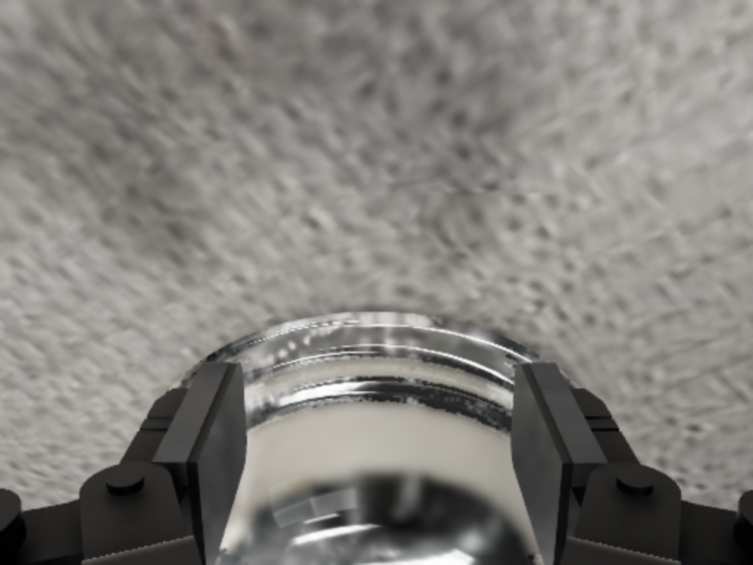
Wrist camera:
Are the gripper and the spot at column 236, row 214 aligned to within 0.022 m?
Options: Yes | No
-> No
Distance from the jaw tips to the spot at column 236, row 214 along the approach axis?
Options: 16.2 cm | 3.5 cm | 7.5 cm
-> 3.5 cm
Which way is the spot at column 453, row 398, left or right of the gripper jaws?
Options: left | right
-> right
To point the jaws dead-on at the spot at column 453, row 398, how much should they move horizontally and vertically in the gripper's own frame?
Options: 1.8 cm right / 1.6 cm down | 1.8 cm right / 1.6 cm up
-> 1.8 cm right / 1.6 cm down
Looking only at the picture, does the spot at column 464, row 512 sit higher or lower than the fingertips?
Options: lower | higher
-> lower
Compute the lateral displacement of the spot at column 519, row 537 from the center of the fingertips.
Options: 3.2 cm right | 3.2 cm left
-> 3.2 cm right
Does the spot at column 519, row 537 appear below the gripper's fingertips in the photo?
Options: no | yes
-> yes
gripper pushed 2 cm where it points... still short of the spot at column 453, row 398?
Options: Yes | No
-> Yes
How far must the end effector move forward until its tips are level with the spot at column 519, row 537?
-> 1.9 cm
